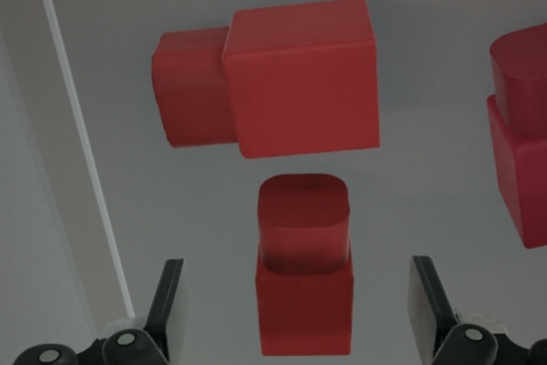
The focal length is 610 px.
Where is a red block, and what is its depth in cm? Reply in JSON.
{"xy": [309, 239], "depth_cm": 18.4}
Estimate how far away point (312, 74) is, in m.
0.15
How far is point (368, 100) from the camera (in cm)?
15.5
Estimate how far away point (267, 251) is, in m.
0.19
